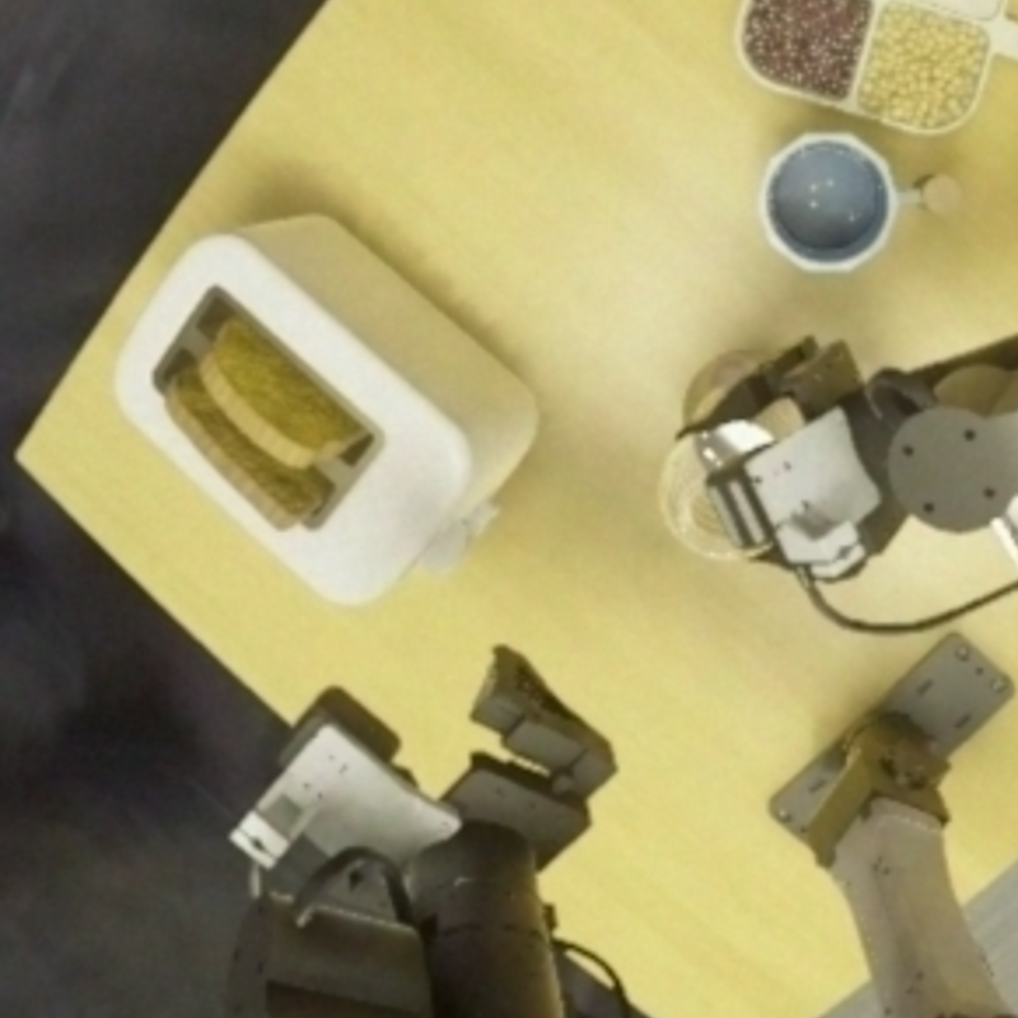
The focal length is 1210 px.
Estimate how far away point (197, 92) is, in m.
1.254
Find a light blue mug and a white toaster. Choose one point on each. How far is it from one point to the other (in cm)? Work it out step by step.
Light blue mug: at (820, 194), depth ≈ 78.4 cm
White toaster: at (397, 495), depth ≈ 69.9 cm
Difference in the image plane ≈ 32.6 cm
Depth difference = 78.4 - 69.9 = 8.5 cm
Total distance = sqrt(difference in the image plane^2 + depth difference^2) = sqrt(32.6^2 + 8.5^2) = 33.7 cm
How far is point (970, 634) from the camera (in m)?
0.822
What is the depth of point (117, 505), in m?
0.928
